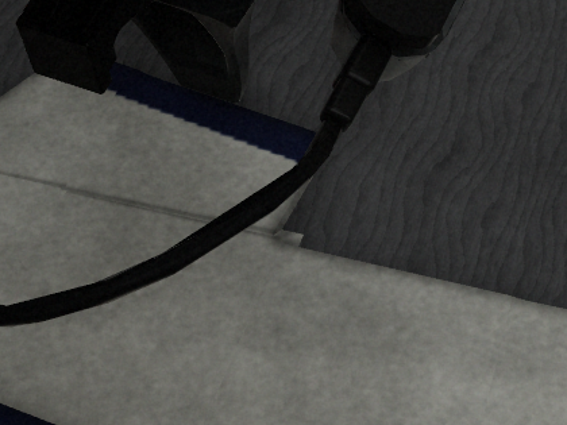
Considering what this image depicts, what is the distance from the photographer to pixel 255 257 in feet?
1.408

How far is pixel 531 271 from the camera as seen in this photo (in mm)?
432

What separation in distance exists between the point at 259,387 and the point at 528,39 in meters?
0.191

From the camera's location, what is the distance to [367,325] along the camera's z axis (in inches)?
16.14

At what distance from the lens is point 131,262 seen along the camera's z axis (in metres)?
0.427

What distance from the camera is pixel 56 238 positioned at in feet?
1.424

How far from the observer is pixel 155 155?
0.460 metres

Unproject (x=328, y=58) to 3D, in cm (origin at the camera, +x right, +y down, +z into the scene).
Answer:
(1.6, -5.5, 50.5)

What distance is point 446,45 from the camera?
51.1 cm

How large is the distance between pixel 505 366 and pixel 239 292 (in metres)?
0.081

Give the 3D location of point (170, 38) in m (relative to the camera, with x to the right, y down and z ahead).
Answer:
(-0.033, -0.052, 0.420)

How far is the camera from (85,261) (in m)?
0.427

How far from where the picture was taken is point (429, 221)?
44.7 cm

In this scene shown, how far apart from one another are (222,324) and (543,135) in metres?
0.138

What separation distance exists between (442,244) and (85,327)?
0.112 meters

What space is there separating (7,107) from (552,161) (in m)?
0.183

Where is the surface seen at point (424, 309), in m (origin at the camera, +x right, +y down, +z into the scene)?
(0.042, 0.029, 0.415)
